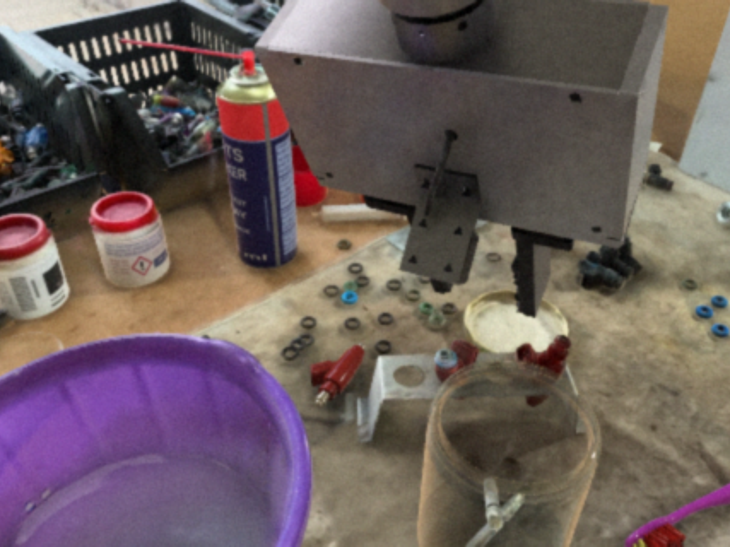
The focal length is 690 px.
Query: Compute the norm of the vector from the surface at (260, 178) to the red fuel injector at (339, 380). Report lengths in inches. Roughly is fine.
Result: 7
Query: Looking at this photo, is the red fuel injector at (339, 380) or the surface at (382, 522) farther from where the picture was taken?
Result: red fuel injector at (339, 380)
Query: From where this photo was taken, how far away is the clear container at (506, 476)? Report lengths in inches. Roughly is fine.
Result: 17
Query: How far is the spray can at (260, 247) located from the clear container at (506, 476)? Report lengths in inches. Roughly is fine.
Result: 11
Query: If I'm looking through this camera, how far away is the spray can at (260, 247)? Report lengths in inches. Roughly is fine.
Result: 24
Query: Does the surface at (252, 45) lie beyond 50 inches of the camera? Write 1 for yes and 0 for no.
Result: 0
